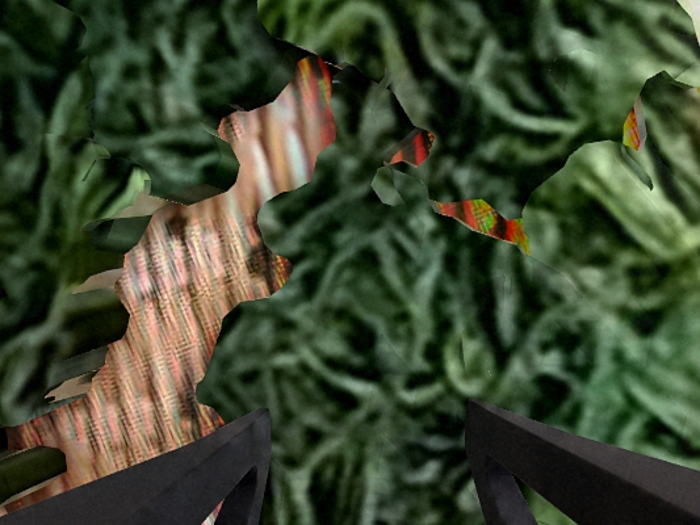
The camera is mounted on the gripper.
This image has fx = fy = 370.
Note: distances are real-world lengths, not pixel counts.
straight-line distance pixel (32, 425) to pixel (175, 193): 8.9 cm
camera-to-pixel (386, 410) distance: 10.7 cm
pixel (670, 439) z-depth: 10.1 cm
dist pixel (670, 439) to pixel (636, 239): 5.5 cm
est. distance pixel (386, 410) to pixel (524, 101): 9.7 cm
estimated depth of pixel (636, 239): 10.3 cm
